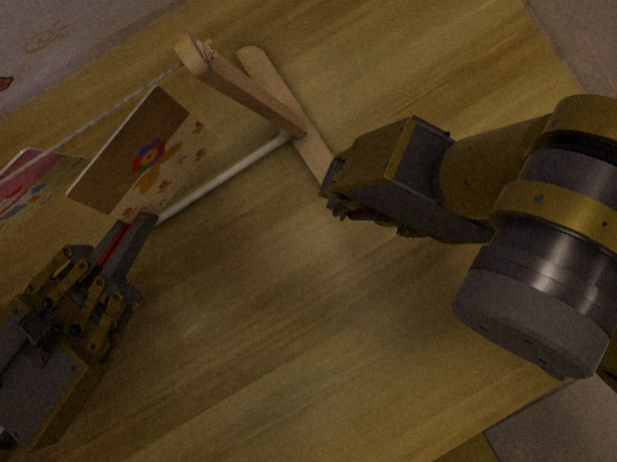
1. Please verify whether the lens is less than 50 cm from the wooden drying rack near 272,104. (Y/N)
N
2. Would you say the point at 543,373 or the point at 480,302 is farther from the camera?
the point at 543,373
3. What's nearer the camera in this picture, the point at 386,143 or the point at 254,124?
the point at 386,143
